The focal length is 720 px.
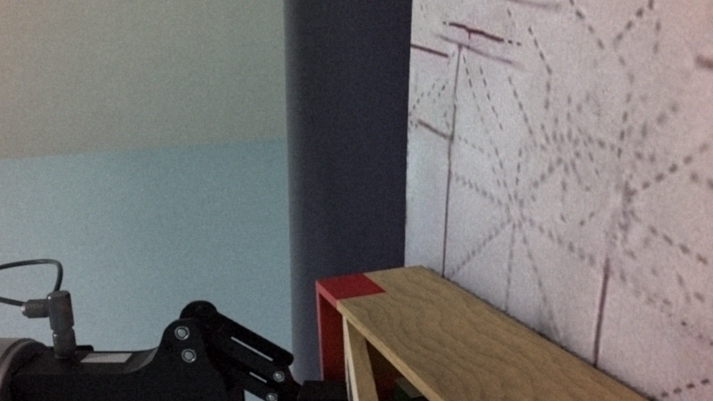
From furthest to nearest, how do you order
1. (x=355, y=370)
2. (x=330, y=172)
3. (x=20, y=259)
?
(x=20, y=259)
(x=330, y=172)
(x=355, y=370)

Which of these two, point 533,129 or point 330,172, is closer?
point 533,129

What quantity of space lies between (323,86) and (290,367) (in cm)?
75.5

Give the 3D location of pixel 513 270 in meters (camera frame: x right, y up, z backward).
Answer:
(0.057, -0.025, -0.264)

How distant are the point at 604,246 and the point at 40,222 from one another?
1.724 meters

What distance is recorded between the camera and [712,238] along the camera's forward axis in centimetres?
17.6

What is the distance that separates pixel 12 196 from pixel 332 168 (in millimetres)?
1699

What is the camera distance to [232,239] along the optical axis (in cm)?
163.8

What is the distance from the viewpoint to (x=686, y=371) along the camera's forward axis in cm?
18.8

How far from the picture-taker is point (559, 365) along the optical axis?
8.77 inches

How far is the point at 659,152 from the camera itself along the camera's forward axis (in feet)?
0.622

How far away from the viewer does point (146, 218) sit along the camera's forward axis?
1758 mm

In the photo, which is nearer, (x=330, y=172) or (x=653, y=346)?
(x=653, y=346)

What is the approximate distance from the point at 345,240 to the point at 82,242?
1308 millimetres

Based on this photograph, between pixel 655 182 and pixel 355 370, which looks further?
pixel 355 370

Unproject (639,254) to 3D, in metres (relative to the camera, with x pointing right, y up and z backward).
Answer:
(0.078, -0.015, -0.201)

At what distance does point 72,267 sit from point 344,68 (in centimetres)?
122.8

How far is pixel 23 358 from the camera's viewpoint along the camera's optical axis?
32.4 cm

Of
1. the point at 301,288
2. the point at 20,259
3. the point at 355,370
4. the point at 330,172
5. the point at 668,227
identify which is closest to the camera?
the point at 668,227

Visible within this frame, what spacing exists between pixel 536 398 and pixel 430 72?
0.156m

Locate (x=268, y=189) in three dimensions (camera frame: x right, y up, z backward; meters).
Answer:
(-0.242, 0.030, -1.984)

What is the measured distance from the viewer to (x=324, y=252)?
1.651 ft

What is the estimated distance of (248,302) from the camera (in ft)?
4.411
